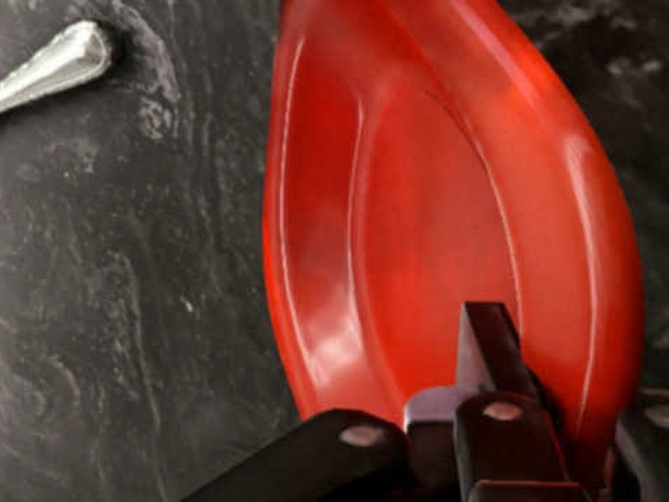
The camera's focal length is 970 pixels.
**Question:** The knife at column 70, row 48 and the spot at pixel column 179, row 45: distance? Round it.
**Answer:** 0.05 metres.

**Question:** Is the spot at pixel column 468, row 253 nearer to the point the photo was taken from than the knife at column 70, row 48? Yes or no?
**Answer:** Yes.

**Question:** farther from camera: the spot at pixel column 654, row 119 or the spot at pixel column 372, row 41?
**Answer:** The spot at pixel column 654, row 119.

